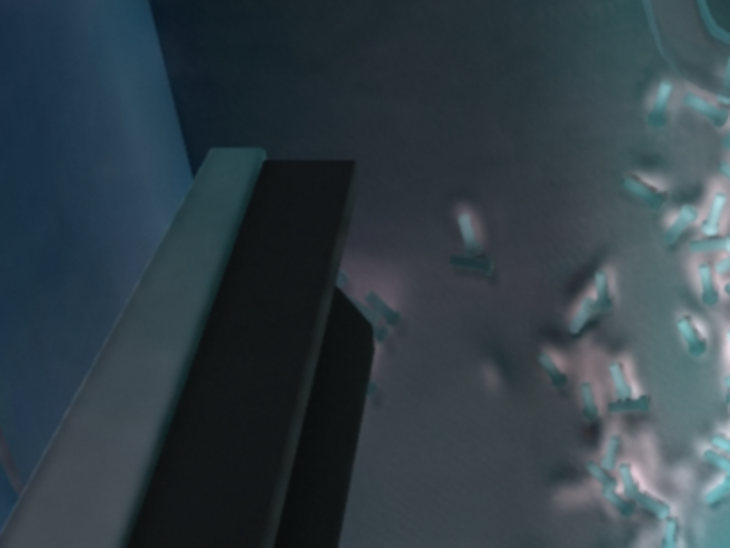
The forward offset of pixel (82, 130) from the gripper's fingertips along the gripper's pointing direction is 0.065 meters.
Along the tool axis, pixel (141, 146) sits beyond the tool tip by 0.089 meters.
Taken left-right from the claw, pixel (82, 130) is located 0.067 meters to the left.
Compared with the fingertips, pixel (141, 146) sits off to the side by 0.068 meters to the left.
